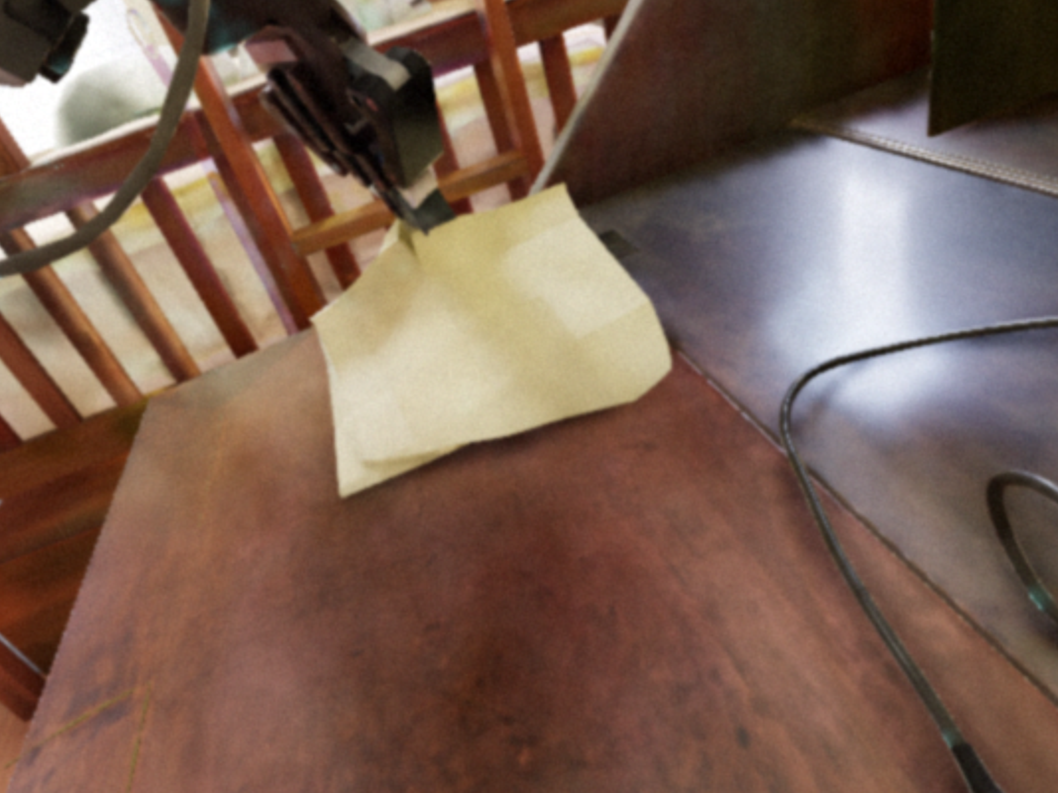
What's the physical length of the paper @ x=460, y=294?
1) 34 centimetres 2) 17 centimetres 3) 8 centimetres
2) 17 centimetres
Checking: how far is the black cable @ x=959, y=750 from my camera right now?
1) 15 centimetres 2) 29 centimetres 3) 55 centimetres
1) 15 centimetres
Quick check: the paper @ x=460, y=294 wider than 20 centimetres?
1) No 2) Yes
1) No
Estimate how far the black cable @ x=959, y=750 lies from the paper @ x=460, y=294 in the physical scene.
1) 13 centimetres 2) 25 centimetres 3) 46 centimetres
2) 25 centimetres
